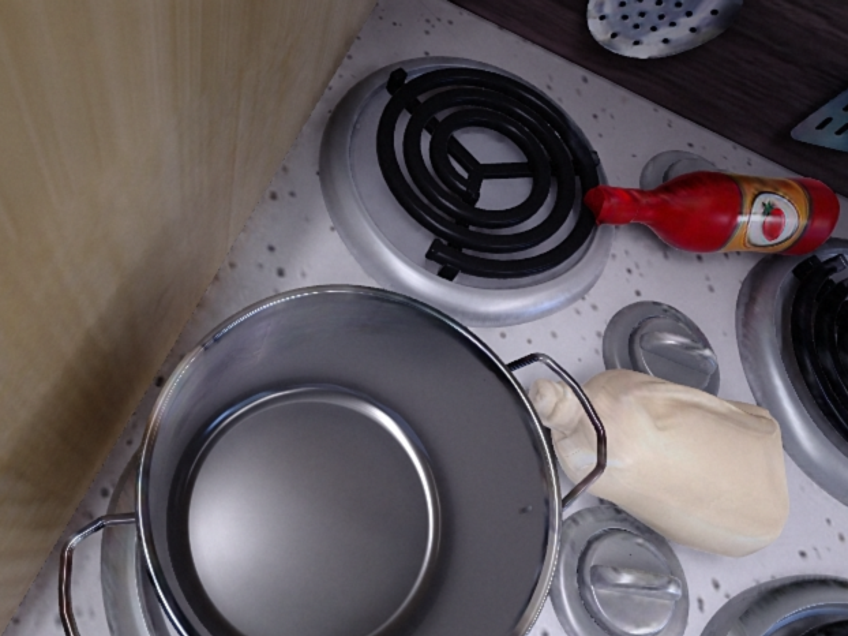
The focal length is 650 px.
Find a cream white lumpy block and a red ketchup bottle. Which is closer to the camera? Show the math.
Cream white lumpy block: pixel (723, 467), depth ≈ 22.0 cm
Red ketchup bottle: pixel (745, 219), depth ≈ 27.1 cm
Compare the depths: 22.0 < 27.1
Closer to the camera: cream white lumpy block
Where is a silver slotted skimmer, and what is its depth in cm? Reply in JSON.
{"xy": [727, 12], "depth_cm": 28.0}
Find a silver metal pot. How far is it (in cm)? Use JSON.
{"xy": [449, 502], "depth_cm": 20.7}
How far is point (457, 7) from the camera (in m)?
0.337
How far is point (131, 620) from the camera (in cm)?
18.8
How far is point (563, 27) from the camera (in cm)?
32.6
